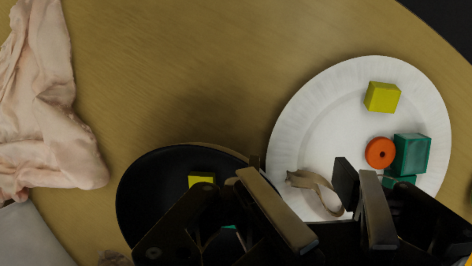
Input: Tell me how much farther the gripper must advance to line up with the tan band at (303, 177). I need it in cm. Just the number.
Output: 6.3
Input: In the robot's wrist image, does the tool tip move up or down to aim at the large teal block at (415, 161)?
Output: down
Input: Say which of the orange ring block at (383, 147) and the pale pink cloth at (15, 142) is closer to the gripper's fingertips.
Output: orange ring block
